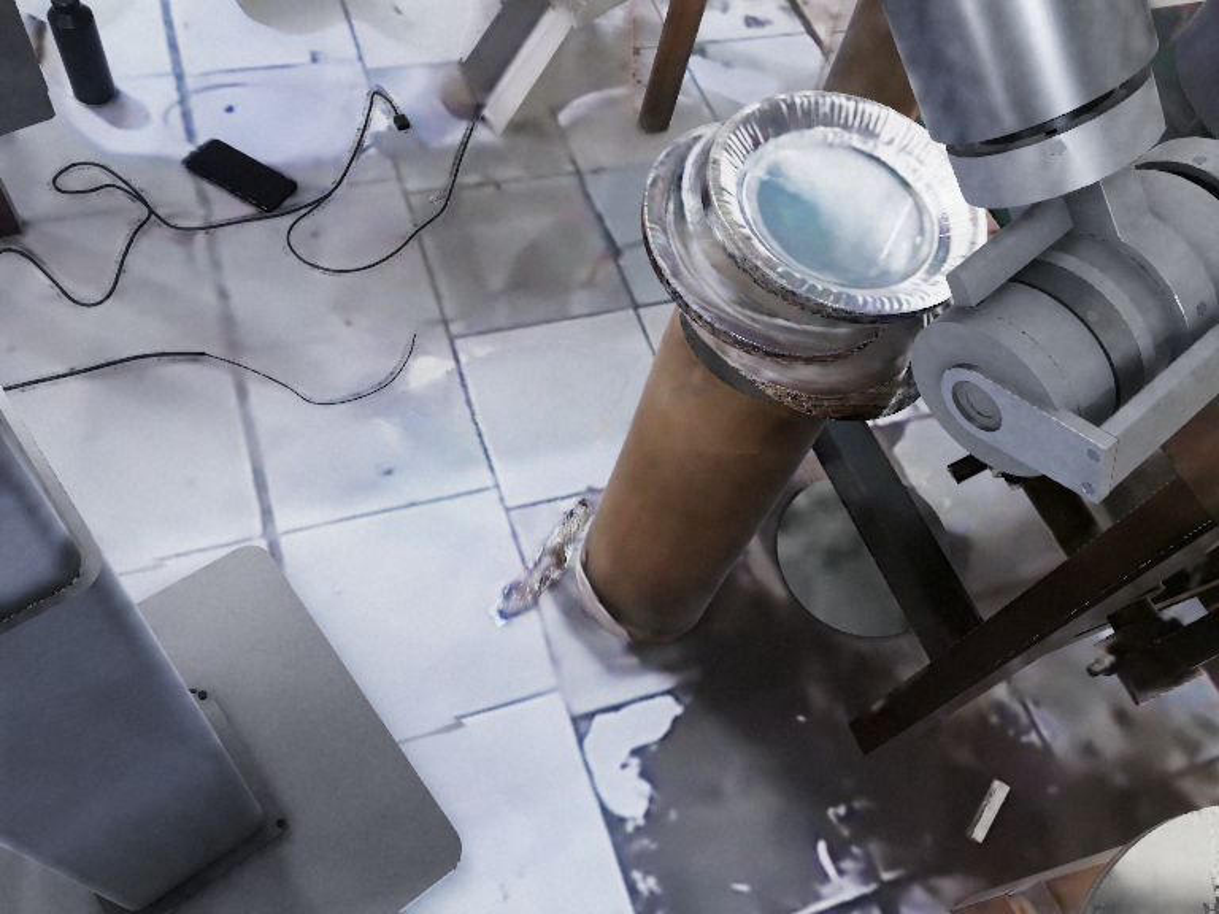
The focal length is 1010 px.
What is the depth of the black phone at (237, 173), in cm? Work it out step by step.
True size ≈ 17.0 cm
Edges: (198, 151), (285, 200)
Size in pixels = sqrt((285 - 198)^2 + (200 - 151)^2) = 100 px
Distance = focal length * true size / size in pixels = 1010 * 17.0 / 100 = 171.7 cm
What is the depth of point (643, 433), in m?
1.071
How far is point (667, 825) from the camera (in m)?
1.243
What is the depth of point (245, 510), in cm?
135.7
